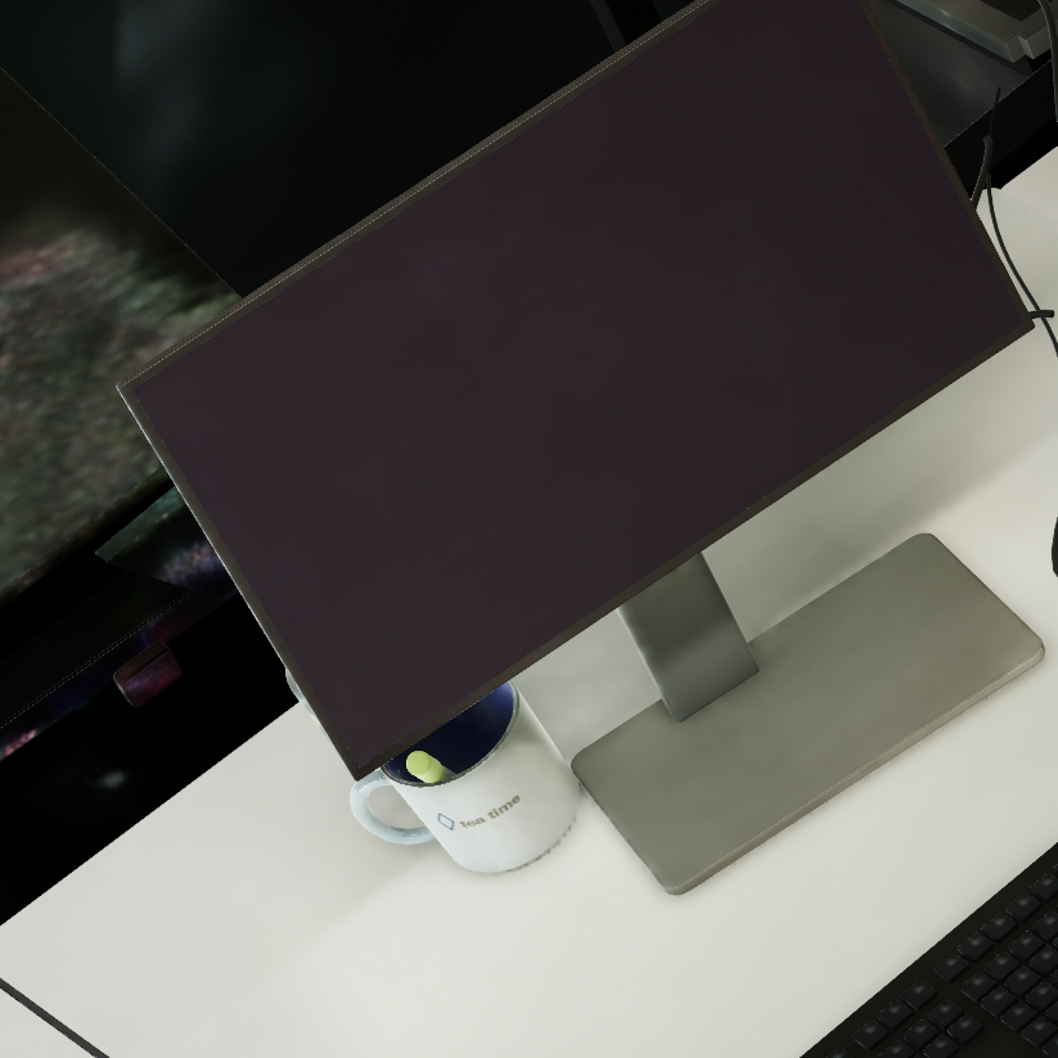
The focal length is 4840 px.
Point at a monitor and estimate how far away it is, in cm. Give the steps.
Pixel: (530, 368)
Opposite edges: (304, 698), (995, 248)
Size in pixels = √((995 - 304)² + (698 - 248)²) = 825 px
Physical size ≈ 49.6 cm
Distance = focal length · physical size / size in pixels = 4840 · 49.6 / 825 = 291.0 cm
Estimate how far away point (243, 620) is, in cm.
368.9
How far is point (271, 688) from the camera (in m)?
3.727
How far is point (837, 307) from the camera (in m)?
2.891
